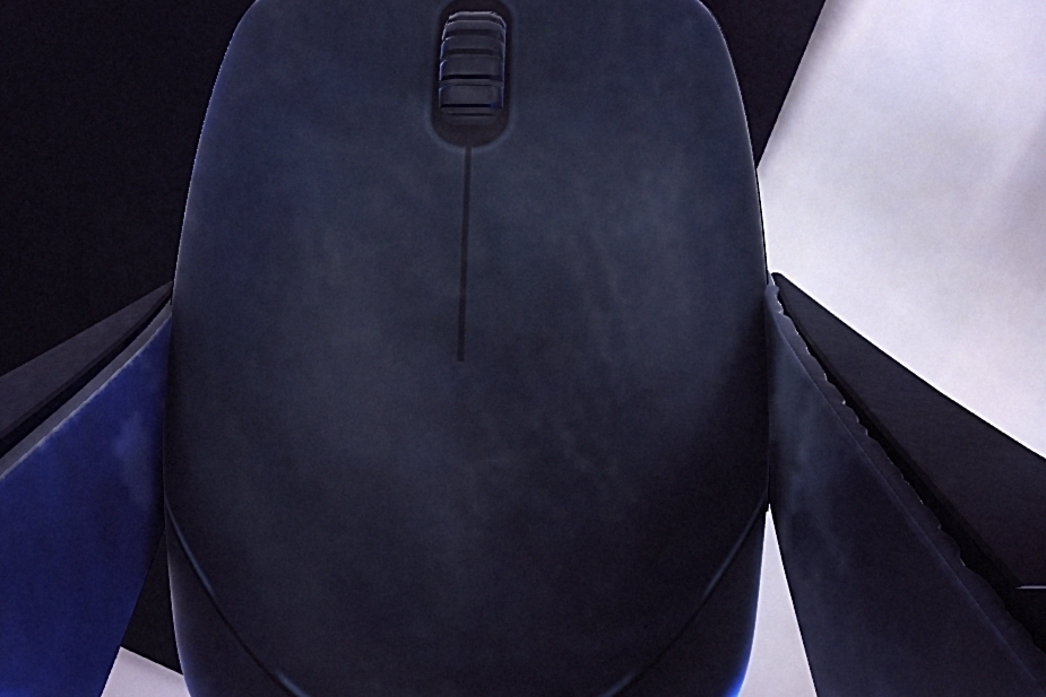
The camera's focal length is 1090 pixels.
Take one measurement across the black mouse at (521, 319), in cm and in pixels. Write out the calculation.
True size ≈ 5.8 cm
Edge pixels: (172, 319), (764, 319)
Size in pixels = 764 − 172 = 592 px
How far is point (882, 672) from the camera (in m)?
0.081
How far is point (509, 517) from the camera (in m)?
0.094
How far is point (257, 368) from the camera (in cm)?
10.1
